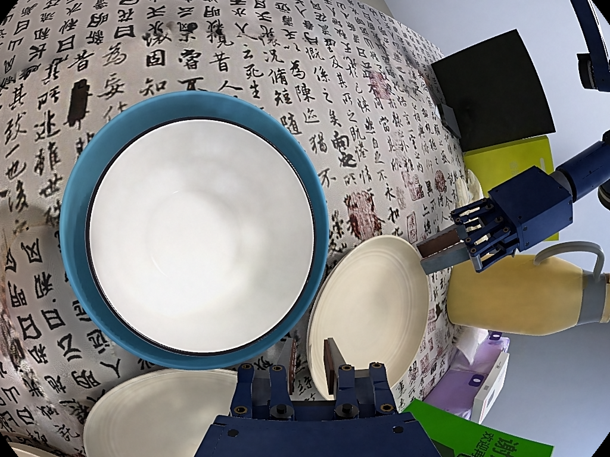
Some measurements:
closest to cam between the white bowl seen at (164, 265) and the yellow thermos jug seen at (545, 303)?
the white bowl
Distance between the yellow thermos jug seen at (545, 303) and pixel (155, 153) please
That's roughly 46.9 cm.
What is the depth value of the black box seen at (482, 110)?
Close to 38.2 cm.
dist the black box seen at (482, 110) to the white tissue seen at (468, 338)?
I'd say 45.5 cm.
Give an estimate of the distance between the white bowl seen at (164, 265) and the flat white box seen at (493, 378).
Best guess: 51.3 cm.
